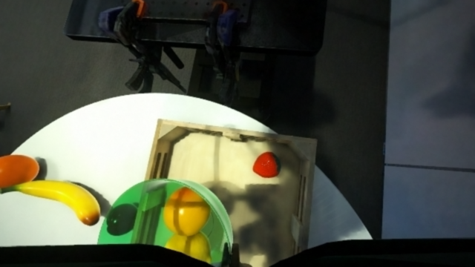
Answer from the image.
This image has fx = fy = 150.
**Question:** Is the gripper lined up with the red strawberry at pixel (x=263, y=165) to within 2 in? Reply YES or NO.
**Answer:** NO.

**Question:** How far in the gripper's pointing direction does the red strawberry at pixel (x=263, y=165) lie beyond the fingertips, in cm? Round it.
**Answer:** 9 cm.

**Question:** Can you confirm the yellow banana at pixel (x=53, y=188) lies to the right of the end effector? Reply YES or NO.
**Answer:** NO.

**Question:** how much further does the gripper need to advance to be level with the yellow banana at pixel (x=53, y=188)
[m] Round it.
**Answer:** 0.15 m.

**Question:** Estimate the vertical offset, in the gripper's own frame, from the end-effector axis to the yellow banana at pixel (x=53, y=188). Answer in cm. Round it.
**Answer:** Up by 3 cm.

